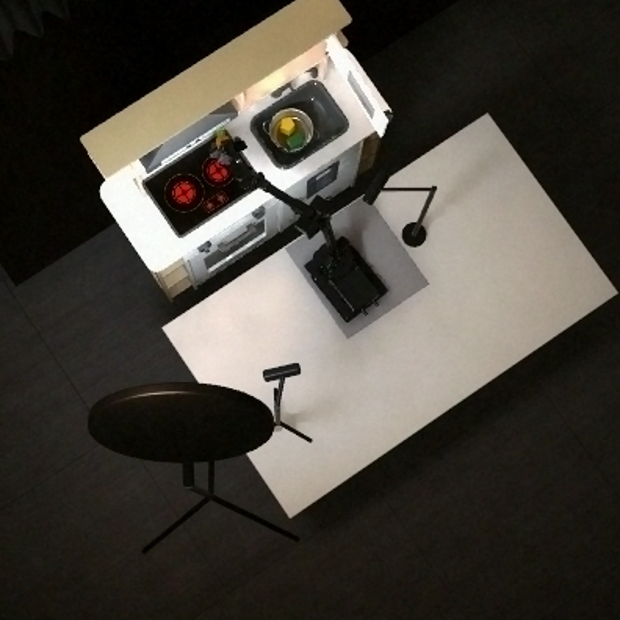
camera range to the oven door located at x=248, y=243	4.0 m
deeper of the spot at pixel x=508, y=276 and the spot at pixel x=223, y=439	the spot at pixel x=508, y=276
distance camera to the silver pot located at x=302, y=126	3.6 m
